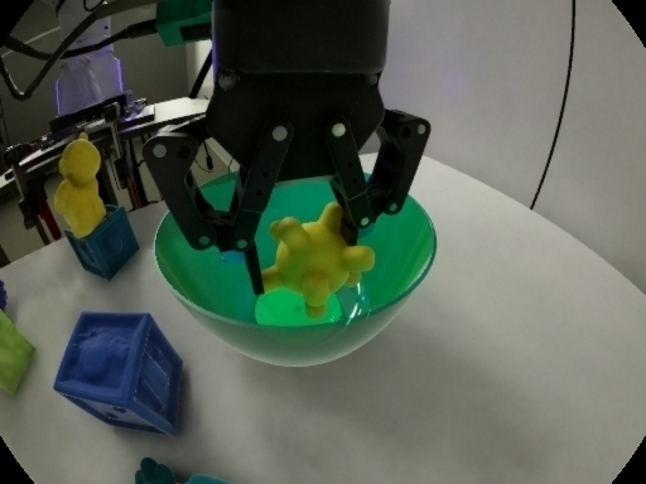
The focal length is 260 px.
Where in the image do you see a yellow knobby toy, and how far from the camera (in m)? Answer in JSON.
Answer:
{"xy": [321, 242], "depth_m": 0.146}

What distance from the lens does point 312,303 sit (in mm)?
131

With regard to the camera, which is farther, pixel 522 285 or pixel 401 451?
pixel 522 285

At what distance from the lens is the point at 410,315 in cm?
18.5

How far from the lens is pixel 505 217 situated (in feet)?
1.062

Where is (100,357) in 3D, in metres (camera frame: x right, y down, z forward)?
(-0.108, 0.056, 0.084)

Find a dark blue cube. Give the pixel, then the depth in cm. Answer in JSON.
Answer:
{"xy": [105, 262], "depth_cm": 18.6}

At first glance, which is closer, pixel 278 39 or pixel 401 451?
pixel 278 39

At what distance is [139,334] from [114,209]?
173mm

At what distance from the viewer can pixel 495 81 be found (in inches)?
12.98

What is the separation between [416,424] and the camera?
11.8 centimetres

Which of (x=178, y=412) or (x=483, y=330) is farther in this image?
(x=483, y=330)

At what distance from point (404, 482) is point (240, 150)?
0.598 feet

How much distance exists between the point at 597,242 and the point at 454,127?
13.90 inches

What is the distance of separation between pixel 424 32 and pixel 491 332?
1.871 feet

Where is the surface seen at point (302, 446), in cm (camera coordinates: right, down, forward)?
(-1.1, 11.0, 10.9)

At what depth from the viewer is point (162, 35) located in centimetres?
10.5

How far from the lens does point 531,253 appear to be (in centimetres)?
25.3

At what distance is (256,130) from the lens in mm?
97
